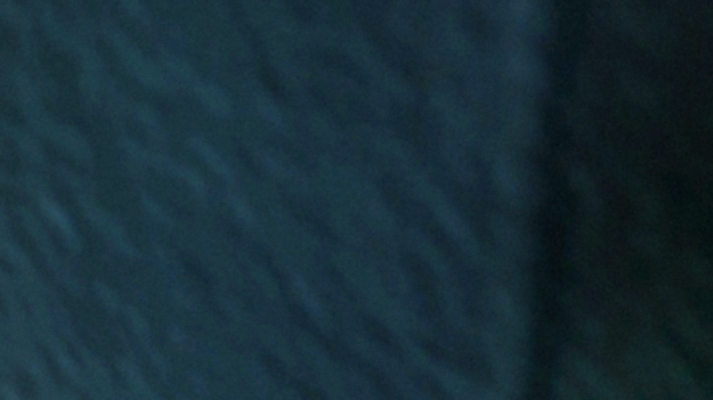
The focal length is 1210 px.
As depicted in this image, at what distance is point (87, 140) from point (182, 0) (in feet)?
0.060

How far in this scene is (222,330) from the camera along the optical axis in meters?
0.117

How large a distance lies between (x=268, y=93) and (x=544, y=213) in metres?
0.026

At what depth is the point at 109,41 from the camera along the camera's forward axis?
0.112 meters

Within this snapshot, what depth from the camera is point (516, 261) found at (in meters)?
0.103

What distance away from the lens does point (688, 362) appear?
3.88 inches

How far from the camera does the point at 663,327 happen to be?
3.90 inches

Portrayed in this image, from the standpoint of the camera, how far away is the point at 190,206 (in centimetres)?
11.4

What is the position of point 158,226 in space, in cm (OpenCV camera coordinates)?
(-1.9, 0.3, 11.6)

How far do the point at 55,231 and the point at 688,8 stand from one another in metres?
0.065

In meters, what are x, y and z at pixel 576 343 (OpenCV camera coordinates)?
(0.019, 0.012, 0.103)

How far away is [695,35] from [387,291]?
1.37 inches

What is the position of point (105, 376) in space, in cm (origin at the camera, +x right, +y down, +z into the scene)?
(-2.6, 1.8, 12.5)

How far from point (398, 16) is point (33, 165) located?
4.2 centimetres

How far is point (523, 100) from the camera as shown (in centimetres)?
9.8

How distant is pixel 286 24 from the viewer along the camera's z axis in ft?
0.341

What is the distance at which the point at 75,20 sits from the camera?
112 millimetres

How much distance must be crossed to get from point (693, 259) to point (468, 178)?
0.019 metres
